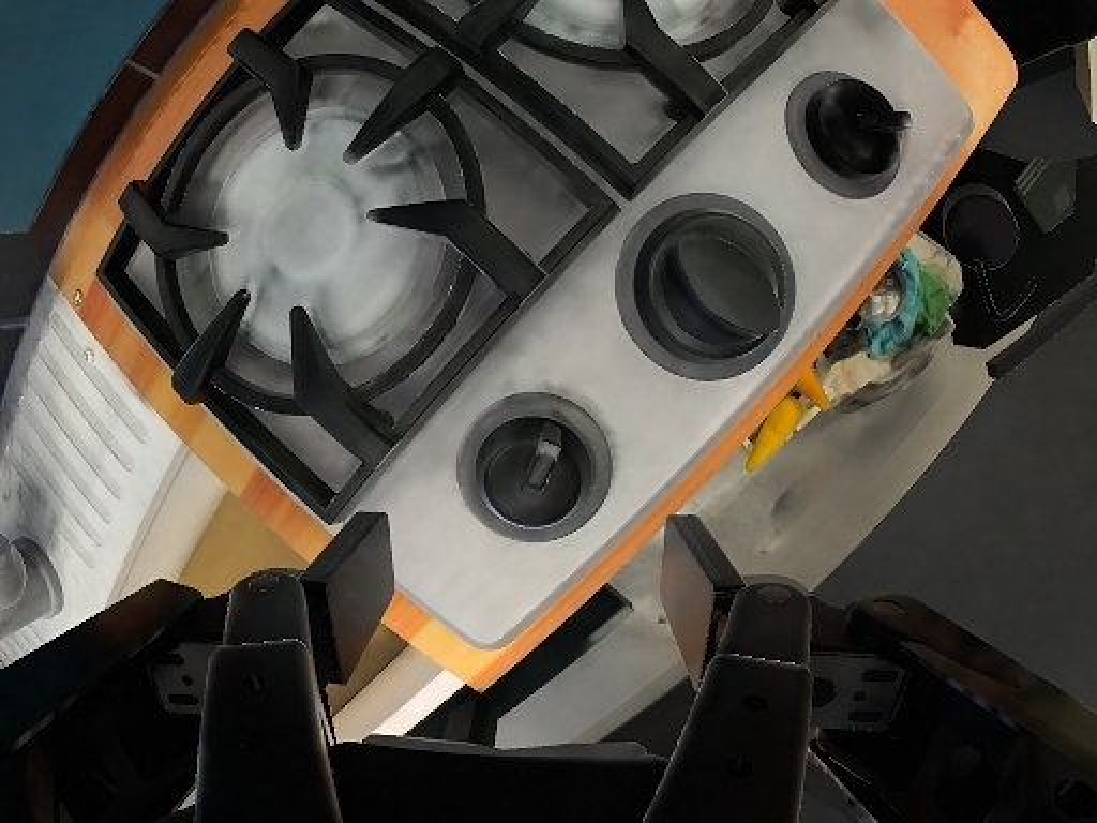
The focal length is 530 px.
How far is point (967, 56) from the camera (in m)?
0.150
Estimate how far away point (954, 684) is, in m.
0.046
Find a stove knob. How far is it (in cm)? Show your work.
Position in the image: (521, 489)
Endpoints: (481, 446), (584, 497)
Span in the image = √((584 - 481)² + (497 - 446)²) = 115 px
Physical span ≈ 3.5 cm
Depth = focal length × physical span / span in the image = 530 × 3.5 / 115 = 16.1 cm
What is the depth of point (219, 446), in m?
0.182
